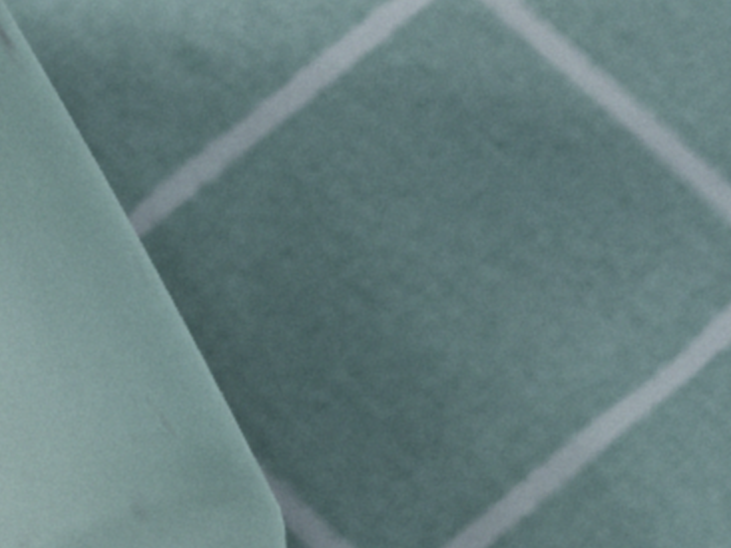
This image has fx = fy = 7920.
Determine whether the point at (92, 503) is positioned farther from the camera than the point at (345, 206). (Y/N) N.
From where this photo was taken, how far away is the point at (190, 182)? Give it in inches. The point at (190, 182) sits 25.6 inches from the camera.
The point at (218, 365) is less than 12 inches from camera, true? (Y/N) N.
